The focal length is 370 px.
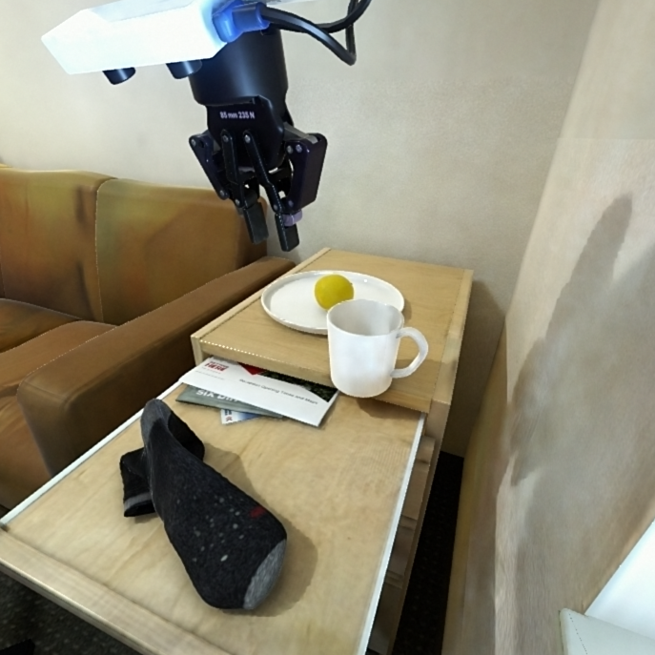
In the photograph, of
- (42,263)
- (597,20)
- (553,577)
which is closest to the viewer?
(553,577)

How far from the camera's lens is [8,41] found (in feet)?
3.94

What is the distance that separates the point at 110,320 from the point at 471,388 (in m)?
1.16

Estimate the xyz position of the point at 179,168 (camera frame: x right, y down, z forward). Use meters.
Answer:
(-0.455, -0.492, 1.149)

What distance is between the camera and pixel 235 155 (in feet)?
1.04

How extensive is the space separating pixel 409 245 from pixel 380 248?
0.08 m

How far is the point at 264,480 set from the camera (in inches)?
15.66

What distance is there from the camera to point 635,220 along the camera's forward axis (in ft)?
0.90

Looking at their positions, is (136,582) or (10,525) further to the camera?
(10,525)

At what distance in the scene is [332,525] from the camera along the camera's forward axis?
0.35 m

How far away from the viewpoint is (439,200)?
893mm

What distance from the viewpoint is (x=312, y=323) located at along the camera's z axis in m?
0.62

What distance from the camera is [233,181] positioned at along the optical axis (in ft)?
1.09

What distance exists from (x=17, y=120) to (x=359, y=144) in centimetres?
127.6

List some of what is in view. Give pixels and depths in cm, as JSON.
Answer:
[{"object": "white cup", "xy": [363, 372], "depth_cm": 43.7}, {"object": "grey booklet", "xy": [202, 399], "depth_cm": 50.2}, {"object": "black sock", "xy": [237, 542], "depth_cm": 29.9}]

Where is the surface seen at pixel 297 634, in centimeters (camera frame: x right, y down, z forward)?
(-2.2, 23.2, 27.7)

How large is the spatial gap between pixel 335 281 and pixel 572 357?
382 mm

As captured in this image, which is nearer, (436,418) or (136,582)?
(136,582)
